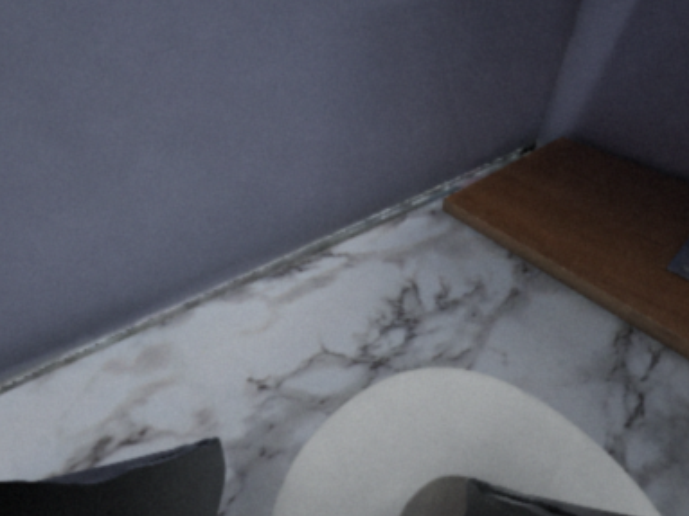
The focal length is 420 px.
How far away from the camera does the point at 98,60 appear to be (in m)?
0.213

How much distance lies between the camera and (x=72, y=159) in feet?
0.776

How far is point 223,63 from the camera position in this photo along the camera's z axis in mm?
253

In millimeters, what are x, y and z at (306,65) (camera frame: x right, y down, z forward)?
(-28, -146, 288)

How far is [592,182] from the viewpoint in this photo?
1.448 feet

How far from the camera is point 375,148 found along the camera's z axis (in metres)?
0.381

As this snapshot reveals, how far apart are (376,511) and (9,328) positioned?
270 mm

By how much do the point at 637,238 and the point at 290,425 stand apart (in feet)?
1.093

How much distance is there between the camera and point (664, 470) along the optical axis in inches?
10.00

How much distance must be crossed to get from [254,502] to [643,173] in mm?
488

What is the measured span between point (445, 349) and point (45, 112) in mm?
285

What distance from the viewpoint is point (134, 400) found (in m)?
0.276

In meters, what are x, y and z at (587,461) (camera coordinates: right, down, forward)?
(0.075, 0.059, 0.141)

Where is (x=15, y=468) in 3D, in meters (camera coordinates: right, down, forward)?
(-0.181, 0.109, 0.247)

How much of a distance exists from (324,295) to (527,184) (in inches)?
10.03

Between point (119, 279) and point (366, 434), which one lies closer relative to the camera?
point (366, 434)

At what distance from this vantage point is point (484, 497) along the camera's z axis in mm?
96

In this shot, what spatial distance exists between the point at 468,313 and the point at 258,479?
0.182m

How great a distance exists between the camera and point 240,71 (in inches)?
10.30
